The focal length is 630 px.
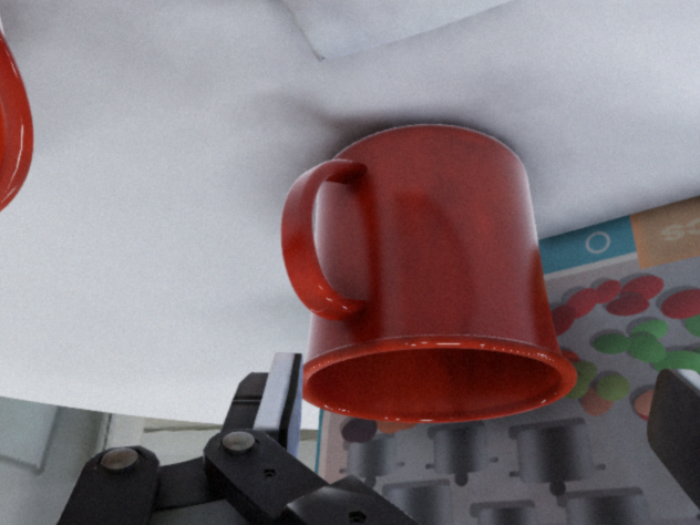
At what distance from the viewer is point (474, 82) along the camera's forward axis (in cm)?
19.6

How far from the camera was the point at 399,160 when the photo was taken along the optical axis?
0.204 meters

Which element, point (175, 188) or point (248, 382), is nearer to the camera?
point (248, 382)

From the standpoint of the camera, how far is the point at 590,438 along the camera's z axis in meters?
0.235

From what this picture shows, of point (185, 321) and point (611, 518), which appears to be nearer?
point (611, 518)

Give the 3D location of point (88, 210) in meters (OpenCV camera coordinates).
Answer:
(-0.110, -0.022, 0.264)

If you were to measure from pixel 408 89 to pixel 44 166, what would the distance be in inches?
5.49

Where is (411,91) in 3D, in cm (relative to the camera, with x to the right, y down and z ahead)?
(1.9, -5.4, 20.0)

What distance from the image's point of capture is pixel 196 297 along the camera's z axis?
34.1cm

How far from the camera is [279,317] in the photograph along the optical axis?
1.195 feet

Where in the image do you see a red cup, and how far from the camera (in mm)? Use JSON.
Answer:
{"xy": [459, 308], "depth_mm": 177}

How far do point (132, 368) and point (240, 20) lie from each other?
0.334 m

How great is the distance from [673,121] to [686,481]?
0.409 feet

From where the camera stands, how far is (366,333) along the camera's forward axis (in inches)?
7.06

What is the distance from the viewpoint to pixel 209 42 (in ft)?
0.599

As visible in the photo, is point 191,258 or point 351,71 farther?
point 191,258

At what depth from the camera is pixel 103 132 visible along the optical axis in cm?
21.9

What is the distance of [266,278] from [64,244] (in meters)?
0.095
